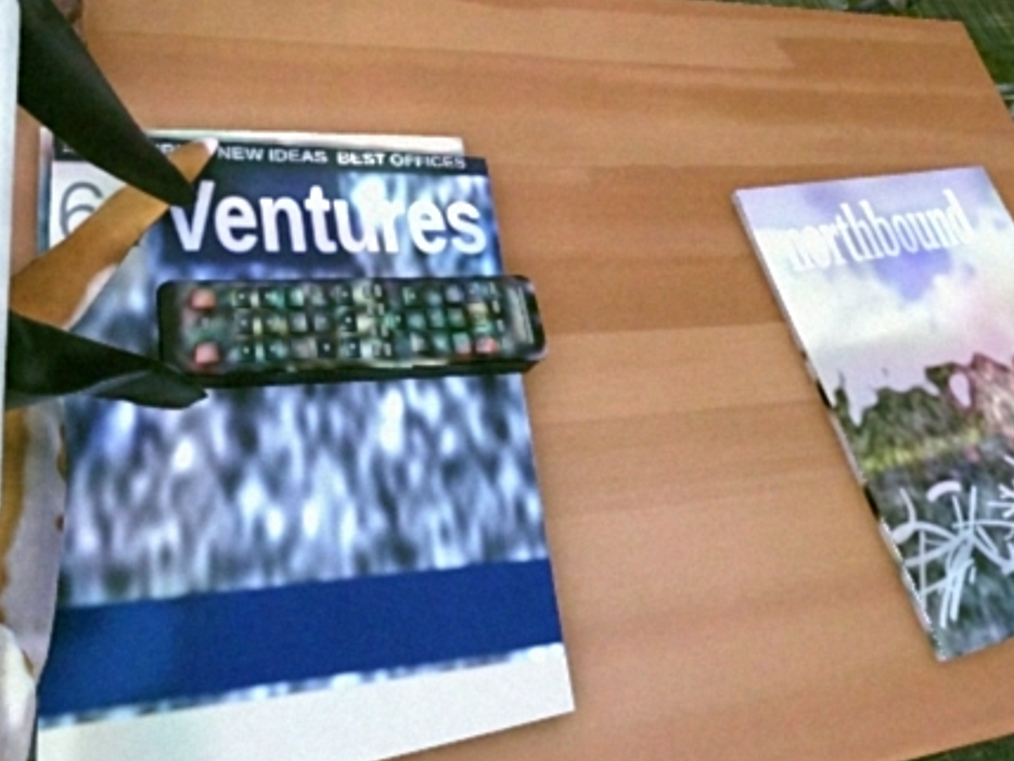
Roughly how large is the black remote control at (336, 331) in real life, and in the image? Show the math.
Physical span ≈ 16.4 cm
Opposite edges: (158, 335), (542, 328)
Apparent span = √((542 - 158)² + (335 - 328)²) = 384 px
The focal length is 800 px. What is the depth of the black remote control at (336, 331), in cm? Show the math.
Distance = focal length · physical span / apparent span = 800 · 16.4 / 384 = 34.2 cm
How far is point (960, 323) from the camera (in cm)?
46.1
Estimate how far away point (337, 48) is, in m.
0.434
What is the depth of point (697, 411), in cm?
40.0
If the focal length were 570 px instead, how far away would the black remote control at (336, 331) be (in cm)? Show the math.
Distance = focal length · physical span / apparent span = 570 · 16.4 / 384 = 24.3 cm
